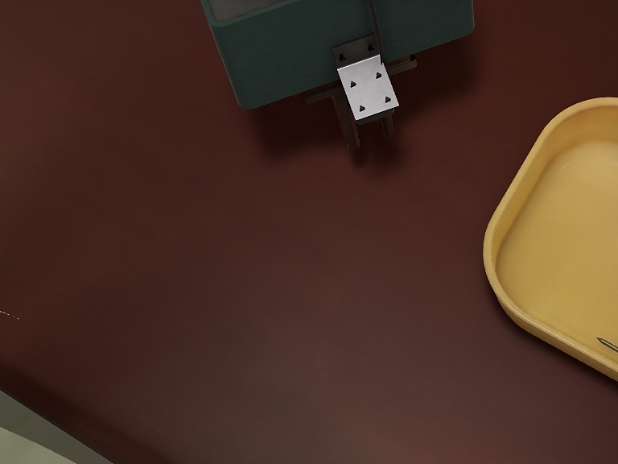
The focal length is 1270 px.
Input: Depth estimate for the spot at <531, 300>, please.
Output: Approximately 84.9cm.
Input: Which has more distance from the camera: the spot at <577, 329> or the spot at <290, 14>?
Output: The spot at <577, 329> is more distant.
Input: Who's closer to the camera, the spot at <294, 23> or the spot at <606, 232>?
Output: Should be the spot at <294, 23>.
